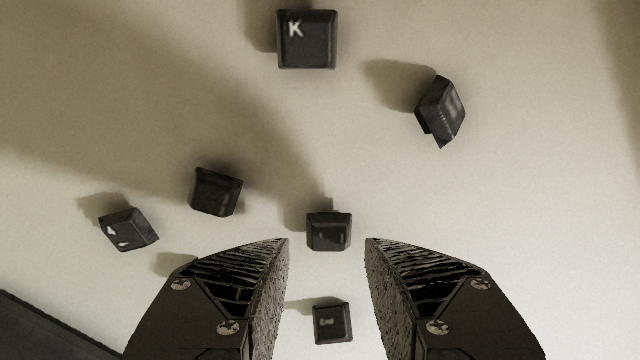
Would the gripper still be short of the point at (334,308) after advancing 13 millimetres in the direction it points? Answer yes or no. Yes
Along the approach direction, how far must the gripper still advance to reach the point at (36,344)? Tell me briefly. The point at (36,344): 17 millimetres.
What left-right shift would put the TCP in line with the point at (36,344)? Answer in a sentence. It comes to 132 millimetres to the left.
In gripper-forward terms, how far away is the point at (11,338) from the tips? Tell me briefly. About 13 millimetres, forward only.
